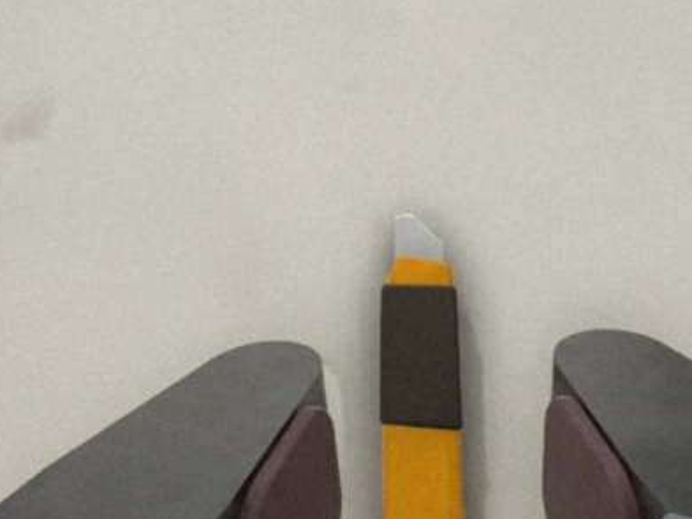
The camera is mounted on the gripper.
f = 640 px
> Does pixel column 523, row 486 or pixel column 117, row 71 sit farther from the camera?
pixel column 117, row 71
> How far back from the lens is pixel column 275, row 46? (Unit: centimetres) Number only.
19.7
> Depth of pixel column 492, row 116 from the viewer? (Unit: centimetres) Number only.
17.9
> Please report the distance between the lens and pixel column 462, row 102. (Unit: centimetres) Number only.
18.1
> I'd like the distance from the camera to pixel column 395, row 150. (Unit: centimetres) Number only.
17.9
